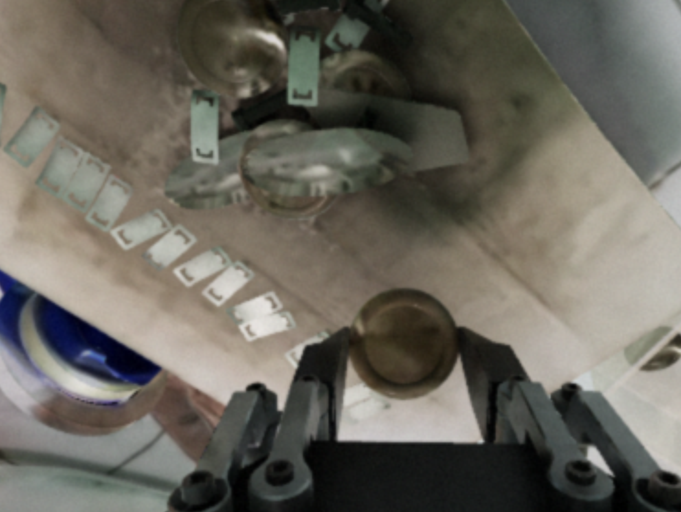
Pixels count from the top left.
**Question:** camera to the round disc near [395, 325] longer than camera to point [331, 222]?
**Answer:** No.

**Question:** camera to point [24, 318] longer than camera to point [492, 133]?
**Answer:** Yes.

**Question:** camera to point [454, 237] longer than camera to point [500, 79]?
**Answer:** Yes.

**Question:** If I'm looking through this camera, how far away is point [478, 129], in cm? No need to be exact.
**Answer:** The estimated depth of point [478, 129] from the camera is 21 centimetres.

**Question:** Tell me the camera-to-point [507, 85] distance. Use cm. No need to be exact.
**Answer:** Point [507, 85] has a depth from the camera of 20 centimetres.

